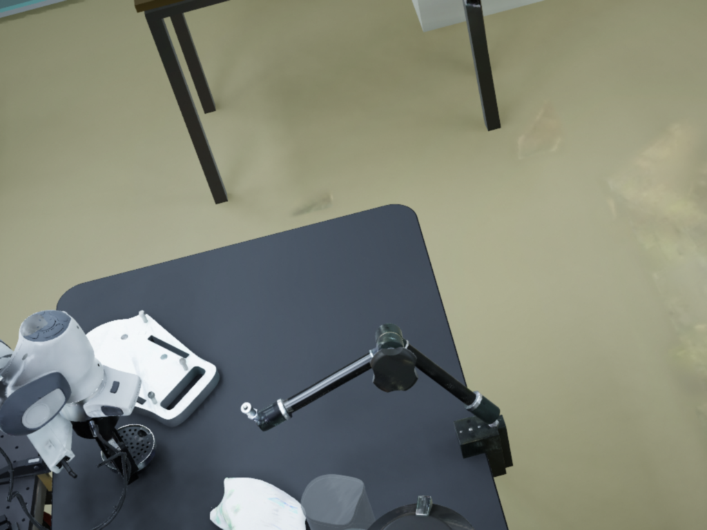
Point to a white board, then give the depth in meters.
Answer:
(139, 356), 2.105 meters

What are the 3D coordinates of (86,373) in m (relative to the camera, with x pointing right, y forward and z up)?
(-0.386, 1.750, -0.157)

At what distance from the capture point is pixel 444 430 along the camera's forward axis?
1897 mm

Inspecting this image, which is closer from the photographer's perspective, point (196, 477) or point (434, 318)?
point (196, 477)

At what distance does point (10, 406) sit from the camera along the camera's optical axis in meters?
1.67

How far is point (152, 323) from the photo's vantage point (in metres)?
2.15

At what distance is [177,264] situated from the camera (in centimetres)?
228.0

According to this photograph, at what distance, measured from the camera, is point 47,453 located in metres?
1.77

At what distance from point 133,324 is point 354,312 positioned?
0.40 metres

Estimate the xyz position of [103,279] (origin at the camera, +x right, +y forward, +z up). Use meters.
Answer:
(-0.472, 2.291, -0.028)

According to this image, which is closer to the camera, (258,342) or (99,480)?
(99,480)

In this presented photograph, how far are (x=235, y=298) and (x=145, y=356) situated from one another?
19.8 centimetres

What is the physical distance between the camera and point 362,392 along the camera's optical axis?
198.2 cm

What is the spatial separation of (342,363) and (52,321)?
0.53 metres

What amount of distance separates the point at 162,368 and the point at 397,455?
0.46 m

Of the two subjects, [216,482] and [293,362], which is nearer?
[216,482]

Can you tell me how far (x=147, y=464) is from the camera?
192.6 centimetres

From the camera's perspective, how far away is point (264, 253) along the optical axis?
2254 millimetres
